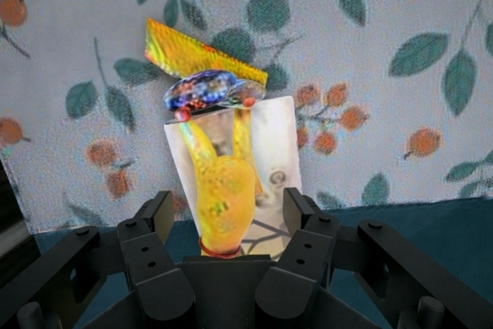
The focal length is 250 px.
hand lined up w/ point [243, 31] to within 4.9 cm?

no

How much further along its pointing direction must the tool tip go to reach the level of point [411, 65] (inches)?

2.5

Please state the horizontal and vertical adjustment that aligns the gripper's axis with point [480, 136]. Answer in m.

right by 0.206, up by 0.032

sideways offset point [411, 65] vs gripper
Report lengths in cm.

right by 14.0

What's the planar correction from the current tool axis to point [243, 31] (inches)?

right by 0.4, up by 4.3

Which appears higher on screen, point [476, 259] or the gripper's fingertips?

the gripper's fingertips

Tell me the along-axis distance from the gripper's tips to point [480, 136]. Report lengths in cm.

6.3

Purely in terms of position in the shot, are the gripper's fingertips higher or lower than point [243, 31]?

lower

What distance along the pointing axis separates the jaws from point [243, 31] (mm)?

62

